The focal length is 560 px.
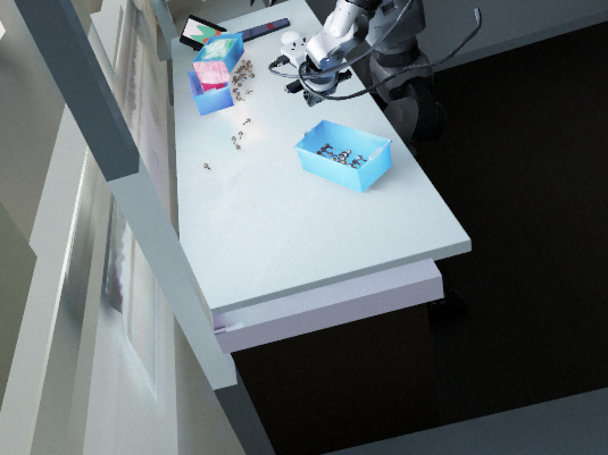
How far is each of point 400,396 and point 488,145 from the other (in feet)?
4.07

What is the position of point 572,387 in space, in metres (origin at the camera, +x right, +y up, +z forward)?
(0.604, -0.358, 1.495)

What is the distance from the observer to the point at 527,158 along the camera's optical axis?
2.07m

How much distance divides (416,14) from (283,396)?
78.9cm

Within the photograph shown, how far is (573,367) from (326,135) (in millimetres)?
887

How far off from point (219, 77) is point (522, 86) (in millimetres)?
1542

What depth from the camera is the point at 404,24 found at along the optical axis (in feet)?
3.77

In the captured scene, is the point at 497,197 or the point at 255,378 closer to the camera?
the point at 255,378

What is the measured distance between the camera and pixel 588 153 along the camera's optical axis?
203.4 centimetres

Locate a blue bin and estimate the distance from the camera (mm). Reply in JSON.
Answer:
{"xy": [363, 175], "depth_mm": 959}

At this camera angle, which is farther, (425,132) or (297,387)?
(425,132)

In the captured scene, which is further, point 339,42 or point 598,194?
point 598,194

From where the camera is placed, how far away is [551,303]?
1.66 m

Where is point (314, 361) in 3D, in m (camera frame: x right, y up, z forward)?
(0.013, -0.235, 1.064)

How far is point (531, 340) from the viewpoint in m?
1.59

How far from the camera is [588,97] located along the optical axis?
2245 mm

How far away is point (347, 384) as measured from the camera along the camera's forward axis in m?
1.13

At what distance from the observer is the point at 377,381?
1143 mm
